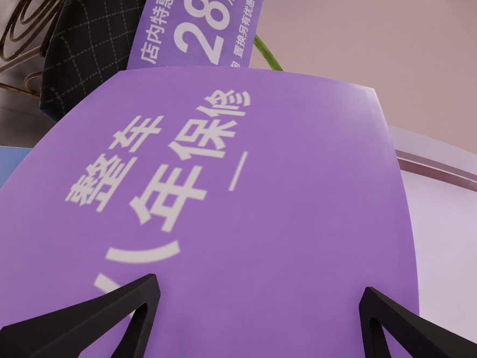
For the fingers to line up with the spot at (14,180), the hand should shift 274mm left.
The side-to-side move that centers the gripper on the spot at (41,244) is 165mm left.
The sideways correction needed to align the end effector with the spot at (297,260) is 20mm right.
